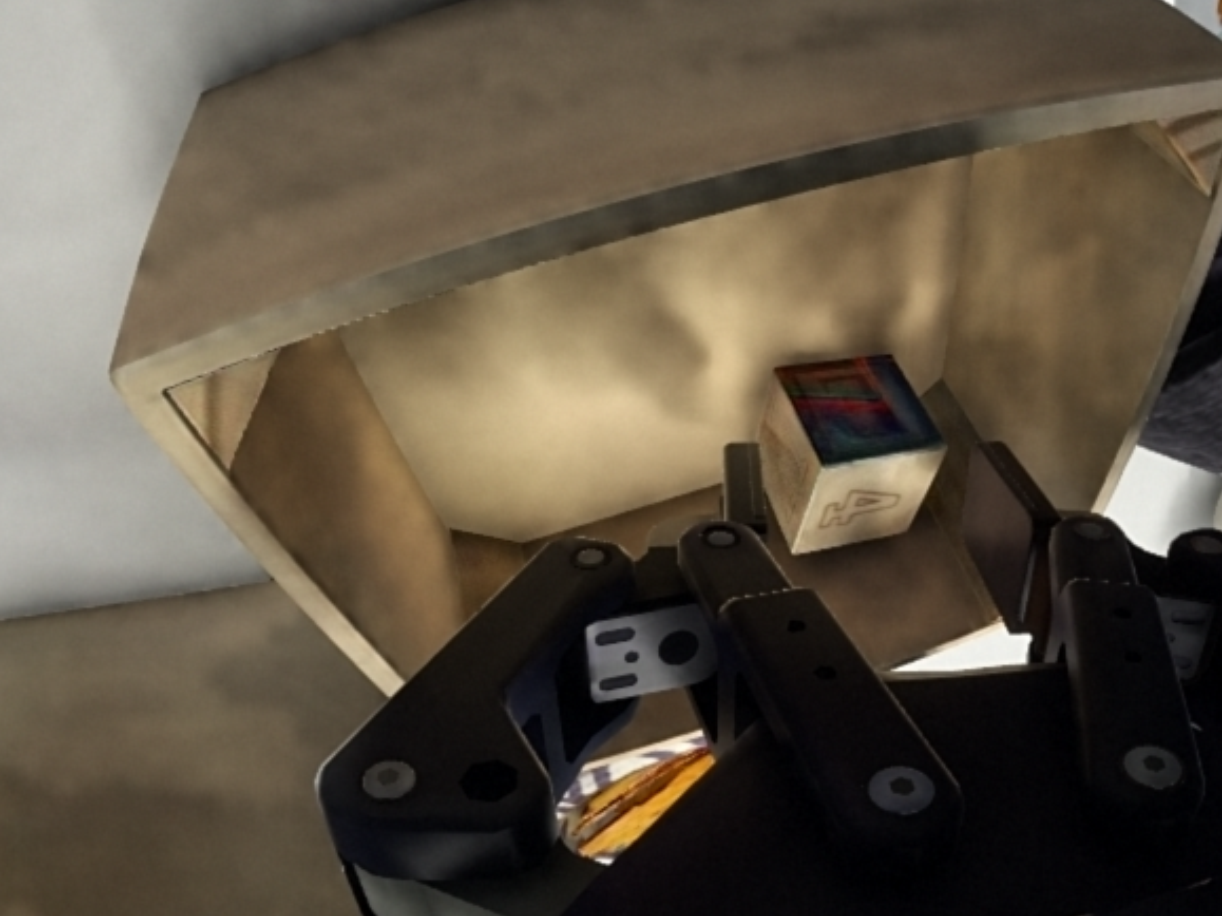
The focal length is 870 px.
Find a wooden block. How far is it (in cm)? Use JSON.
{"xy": [864, 450], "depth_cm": 16.9}
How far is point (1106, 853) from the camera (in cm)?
6.8
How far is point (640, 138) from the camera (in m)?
0.080
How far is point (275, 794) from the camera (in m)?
0.155
